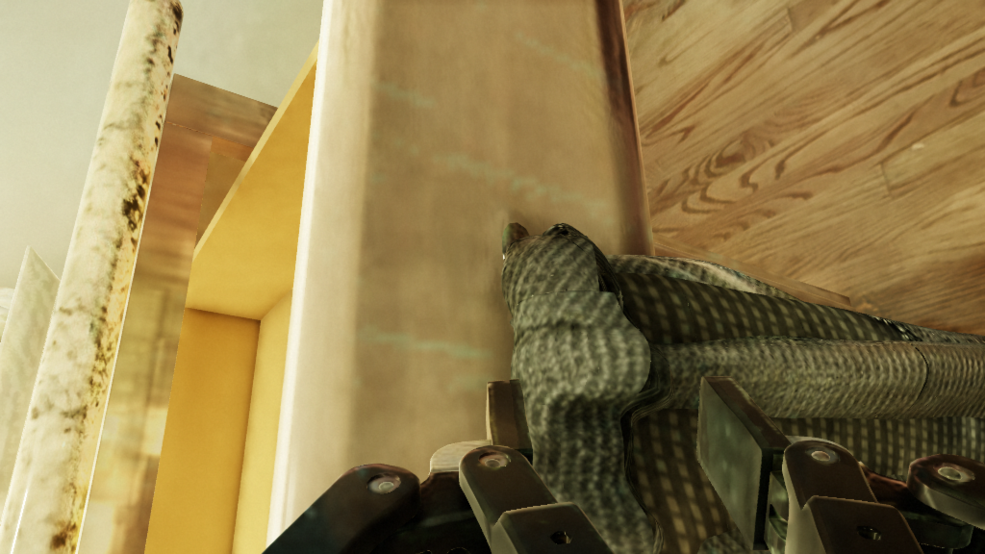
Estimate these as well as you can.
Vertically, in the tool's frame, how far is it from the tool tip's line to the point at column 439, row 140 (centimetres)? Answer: up 6.2
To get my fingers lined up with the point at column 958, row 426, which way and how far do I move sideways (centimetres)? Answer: right 14.6
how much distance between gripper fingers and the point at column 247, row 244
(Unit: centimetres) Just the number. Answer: 43.7
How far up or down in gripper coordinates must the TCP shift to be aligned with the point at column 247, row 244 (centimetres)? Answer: down 2.9
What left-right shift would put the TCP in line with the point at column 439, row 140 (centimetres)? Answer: left 4.4
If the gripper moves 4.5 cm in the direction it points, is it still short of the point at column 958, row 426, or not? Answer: yes
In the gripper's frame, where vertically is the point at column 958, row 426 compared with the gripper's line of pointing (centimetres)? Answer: down 4.2
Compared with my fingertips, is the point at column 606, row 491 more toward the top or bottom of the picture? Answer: bottom
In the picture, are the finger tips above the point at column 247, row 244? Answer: no
